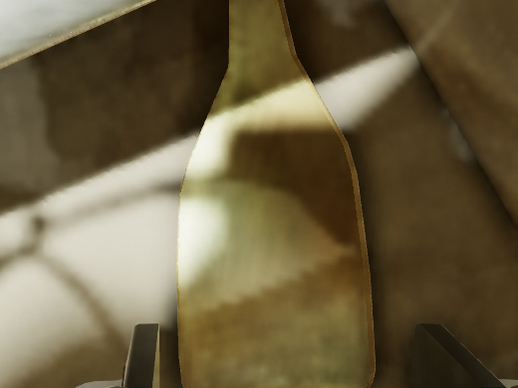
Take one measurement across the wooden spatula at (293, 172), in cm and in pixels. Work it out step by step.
Actual span ≈ 5.7 cm
Endpoints: (183, 176), (355, 170)
Span in the image = √((355 − 183)² + (176 − 170)²) = 172 px
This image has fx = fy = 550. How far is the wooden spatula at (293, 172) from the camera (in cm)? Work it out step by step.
Distance from the camera = focal length × actual span ÷ span in the image = 550 × 5.7 ÷ 172 = 18.2 cm
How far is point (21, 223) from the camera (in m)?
0.212
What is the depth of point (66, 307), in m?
0.198
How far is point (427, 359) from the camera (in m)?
0.147
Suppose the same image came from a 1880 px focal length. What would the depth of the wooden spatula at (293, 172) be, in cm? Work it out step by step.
Distance from the camera = focal length × actual span ÷ span in the image = 1880 × 5.7 ÷ 172 = 62.3 cm
